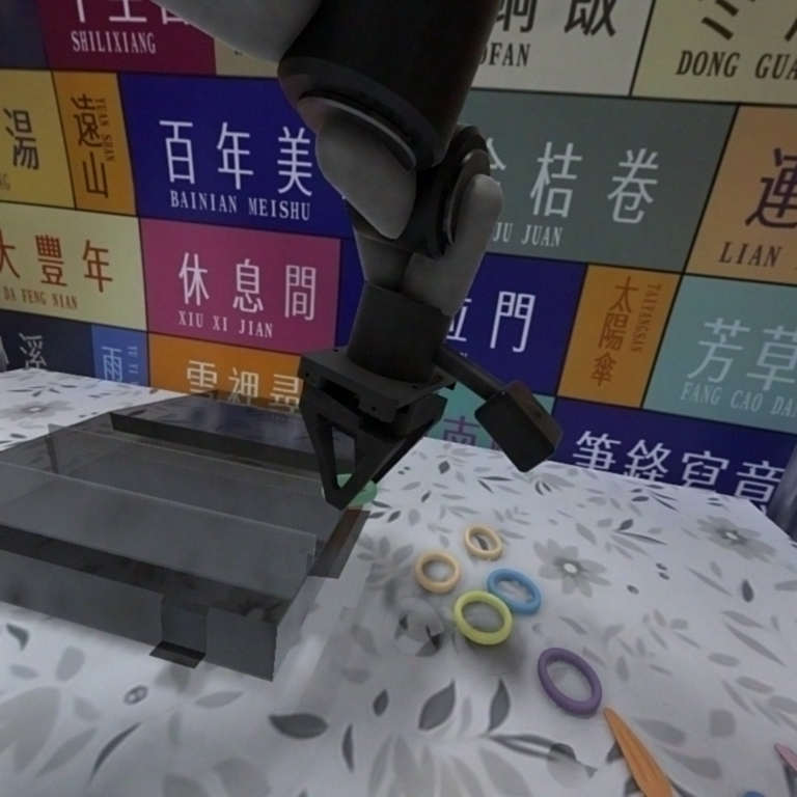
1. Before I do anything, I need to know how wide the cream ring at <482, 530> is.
3.5 cm
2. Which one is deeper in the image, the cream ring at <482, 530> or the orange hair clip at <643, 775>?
the cream ring
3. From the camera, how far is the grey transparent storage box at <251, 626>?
22.2 cm
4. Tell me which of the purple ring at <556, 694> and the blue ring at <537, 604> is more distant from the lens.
the blue ring
